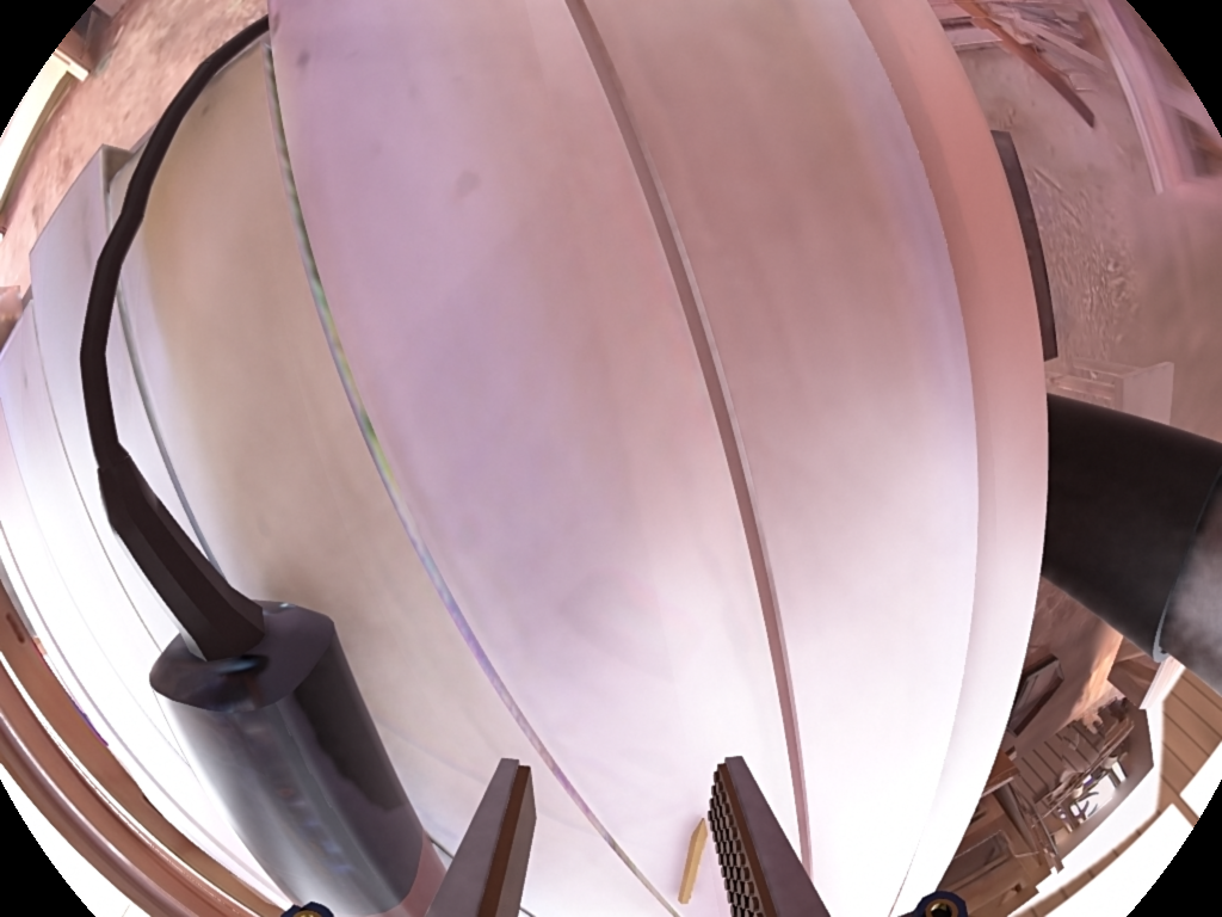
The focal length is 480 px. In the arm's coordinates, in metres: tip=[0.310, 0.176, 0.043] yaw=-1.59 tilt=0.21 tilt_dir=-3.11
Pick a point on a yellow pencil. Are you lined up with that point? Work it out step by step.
Yellow pencil: pixel (690, 874)
Spot straight below the gripper: (619, 728)
Gap right in the image: about 0.032 m
Gap up in the image: about -0.100 m
Image right, in the arm's axes = (cos(yaw), sin(yaw)) = (cos(-1.59), sin(-1.59)) = (-0.019, -1.000)
Image up, in the arm's axes = (-sin(yaw), cos(yaw)) = (1.000, -0.019)
Move = gap right * image right + gap up * image up = 0.032 * (-0.019, -1.000) + (-0.100) * (1.000, -0.019) = (-0.101, -0.030) m
Goal = tip + move = (0.310, 0.176) + (-0.101, -0.030) = (0.209, 0.146) m
Length of the move = sqrt((-0.101)^2 + (-0.030)^2) = 0.105 m
Lined up (within 0.02 m)? 0.105 >= 0.02, so no
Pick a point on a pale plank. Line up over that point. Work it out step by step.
Pale plank: pixel (93, 590)
Spot straight below the gripper: (619, 728)
Gap right in the image: about -0.231 m
Gap up in the image: about 0.021 m
Image right, in the arm's axes = (cos(yaw), sin(yaw)) = (cos(-1.59), sin(-1.59)) = (-0.019, -1.000)
Image up, in the arm's axes = (-sin(yaw), cos(yaw)) = (1.000, -0.019)
Move = gap right * image right + gap up * image up = -0.231 * (-0.019, -1.000) + 0.021 * (1.000, -0.019) = (0.025, 0.231) m
Goal = tip + move = (0.310, 0.176) + (0.025, 0.231) = (0.335, 0.407) m
Length of the move = sqrt(0.025^2 + 0.231^2) = 0.232 m
Already lined up (within 0.02 m)? 0.232 >= 0.02, so no
